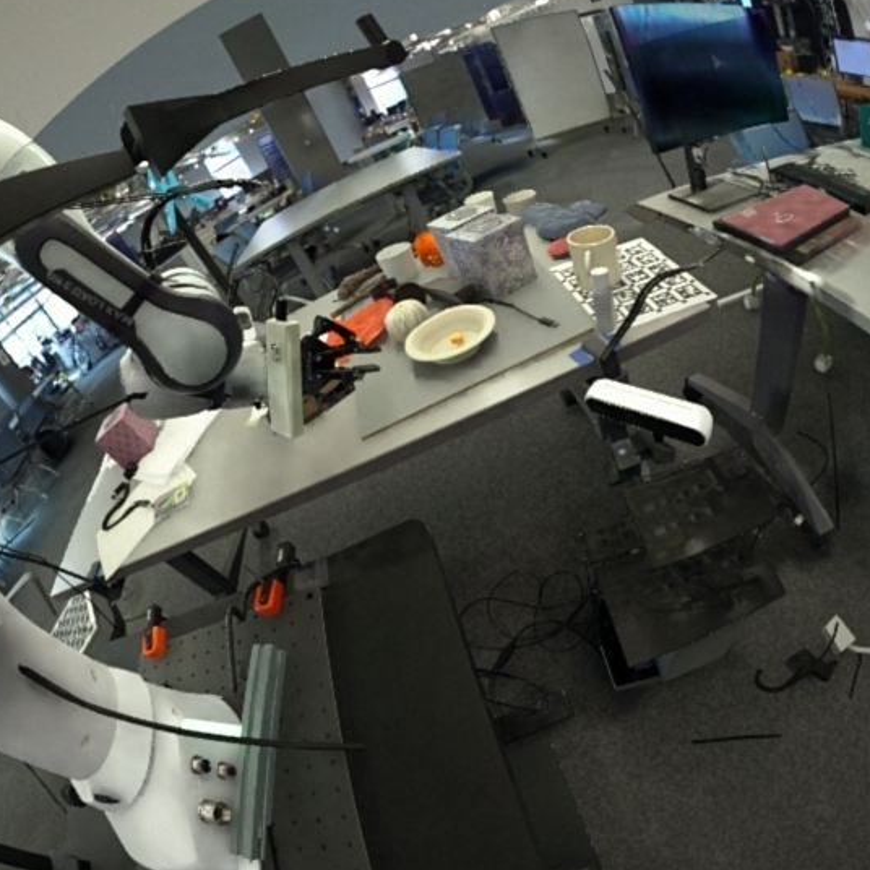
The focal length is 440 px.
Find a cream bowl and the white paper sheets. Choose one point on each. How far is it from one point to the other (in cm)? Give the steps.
Cream bowl: at (429, 336), depth ≈ 76.6 cm
White paper sheets: at (161, 458), depth ≈ 91.0 cm
Difference in the image plane ≈ 68.7 cm
Depth difference = 91.0 - 76.6 = 14.4 cm
Straight-line distance = √(difference in the image plane² + depth difference²) = √(68.7² + 14.4²) = 70.2 cm
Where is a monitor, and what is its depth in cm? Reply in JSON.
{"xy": [702, 70], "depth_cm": 59.8}
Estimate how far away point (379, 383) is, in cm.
75.3
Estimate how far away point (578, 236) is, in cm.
71.4
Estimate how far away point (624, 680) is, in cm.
80.1
